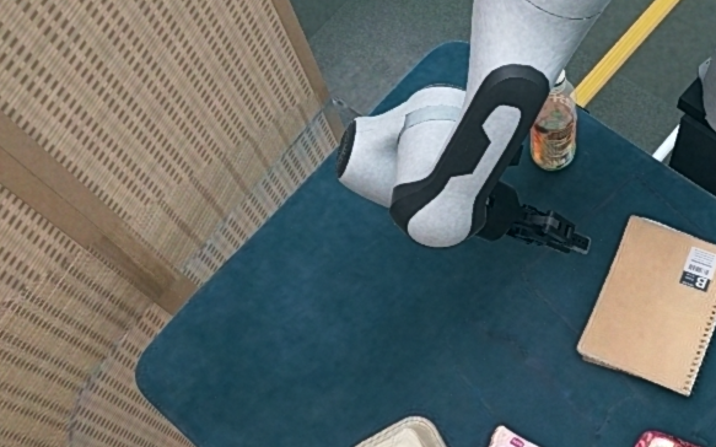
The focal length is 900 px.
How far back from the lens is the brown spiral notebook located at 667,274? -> about 1.17 metres
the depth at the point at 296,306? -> about 1.28 metres
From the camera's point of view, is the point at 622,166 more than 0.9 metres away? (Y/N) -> Y
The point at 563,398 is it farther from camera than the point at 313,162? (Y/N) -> N
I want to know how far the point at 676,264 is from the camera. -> about 1.17 metres
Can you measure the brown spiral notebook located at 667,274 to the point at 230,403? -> about 0.62 metres
